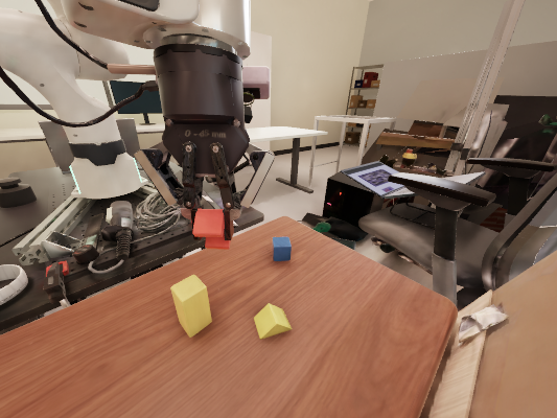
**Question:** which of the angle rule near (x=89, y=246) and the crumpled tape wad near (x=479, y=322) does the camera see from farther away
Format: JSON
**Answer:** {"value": "angle rule"}

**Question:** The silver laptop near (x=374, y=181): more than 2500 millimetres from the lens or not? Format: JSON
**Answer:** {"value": false}

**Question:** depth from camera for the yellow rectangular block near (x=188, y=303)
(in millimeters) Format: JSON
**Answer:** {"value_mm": 219}

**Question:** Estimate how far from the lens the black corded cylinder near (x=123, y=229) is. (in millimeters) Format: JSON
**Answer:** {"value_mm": 436}

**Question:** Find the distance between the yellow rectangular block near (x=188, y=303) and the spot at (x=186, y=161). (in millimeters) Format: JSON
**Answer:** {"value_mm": 147}

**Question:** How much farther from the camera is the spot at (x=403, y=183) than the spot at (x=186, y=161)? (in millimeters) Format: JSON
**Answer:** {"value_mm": 452}

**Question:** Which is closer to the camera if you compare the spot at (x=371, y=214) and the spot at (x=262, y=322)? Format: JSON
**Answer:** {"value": "spot at (x=262, y=322)"}

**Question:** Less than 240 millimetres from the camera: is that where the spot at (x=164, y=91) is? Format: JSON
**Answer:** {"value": true}

